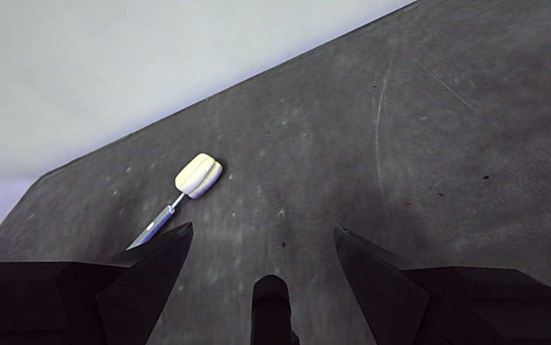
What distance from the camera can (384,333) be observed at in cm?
8.5

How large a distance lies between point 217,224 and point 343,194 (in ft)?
0.628

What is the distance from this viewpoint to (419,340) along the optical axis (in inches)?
2.79

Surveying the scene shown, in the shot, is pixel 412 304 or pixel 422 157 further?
pixel 422 157

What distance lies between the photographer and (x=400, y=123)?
32.6 cm

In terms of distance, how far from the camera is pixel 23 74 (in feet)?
1.610

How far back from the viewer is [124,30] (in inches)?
18.84

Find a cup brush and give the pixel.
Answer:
[191, 185]

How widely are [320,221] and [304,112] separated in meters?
0.242

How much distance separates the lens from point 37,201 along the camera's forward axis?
1.843ft

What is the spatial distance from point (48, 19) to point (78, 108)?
21.0 cm

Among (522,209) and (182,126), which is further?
(182,126)

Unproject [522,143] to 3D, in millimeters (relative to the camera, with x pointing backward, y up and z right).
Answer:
(-250, 34, 291)

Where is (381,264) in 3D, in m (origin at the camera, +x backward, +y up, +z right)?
(-0.088, -0.040, 0.045)

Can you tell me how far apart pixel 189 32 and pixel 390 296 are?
634 millimetres

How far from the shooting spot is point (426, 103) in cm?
33.5

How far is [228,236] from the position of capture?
29.5 centimetres

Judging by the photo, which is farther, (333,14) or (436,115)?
(333,14)
